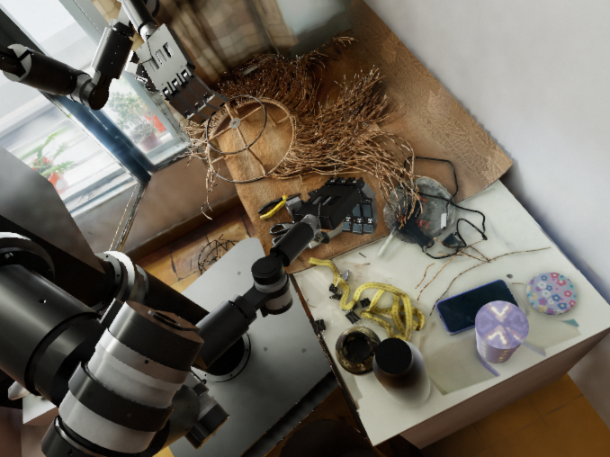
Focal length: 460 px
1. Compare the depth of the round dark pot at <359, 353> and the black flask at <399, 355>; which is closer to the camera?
That would be the black flask.
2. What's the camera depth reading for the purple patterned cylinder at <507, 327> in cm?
Maybe 81.6 cm.
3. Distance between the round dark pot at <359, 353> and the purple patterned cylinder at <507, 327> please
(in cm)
~29.8 cm
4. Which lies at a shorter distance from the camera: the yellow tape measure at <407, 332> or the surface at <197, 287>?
Closer: the yellow tape measure at <407, 332>
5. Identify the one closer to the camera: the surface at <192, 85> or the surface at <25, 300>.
The surface at <25, 300> is the nearer one.
